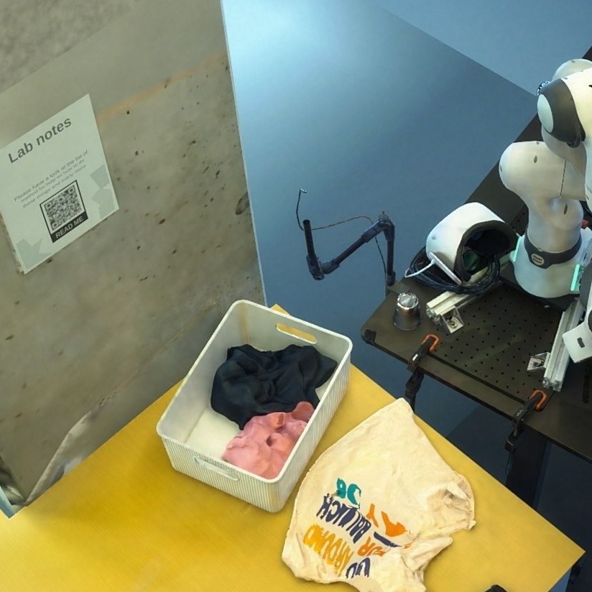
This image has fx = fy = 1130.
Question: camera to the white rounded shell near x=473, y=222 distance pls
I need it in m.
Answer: About 2.54 meters from the camera.

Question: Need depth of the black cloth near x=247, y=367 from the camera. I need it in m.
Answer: It's about 2.48 meters away.

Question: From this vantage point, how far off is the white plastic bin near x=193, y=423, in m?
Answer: Approximately 2.50 meters.

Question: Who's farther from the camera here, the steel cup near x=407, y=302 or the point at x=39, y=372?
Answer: the steel cup near x=407, y=302

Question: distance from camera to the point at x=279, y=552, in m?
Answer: That's 2.32 meters.

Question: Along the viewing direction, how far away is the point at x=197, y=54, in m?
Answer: It's roughly 2.01 meters from the lens.

